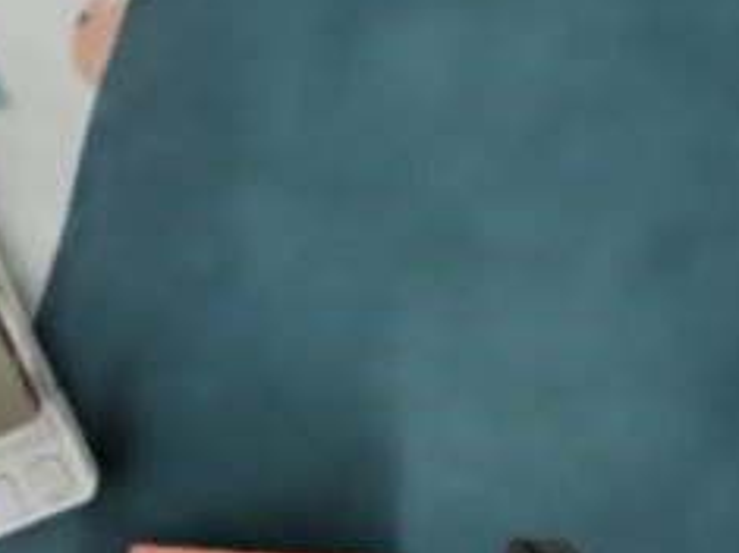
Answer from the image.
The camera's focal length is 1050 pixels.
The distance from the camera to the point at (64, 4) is 243 mm.
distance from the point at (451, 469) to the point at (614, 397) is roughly 44 mm
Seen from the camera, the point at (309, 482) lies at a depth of 271 mm.
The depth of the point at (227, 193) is 256 mm.
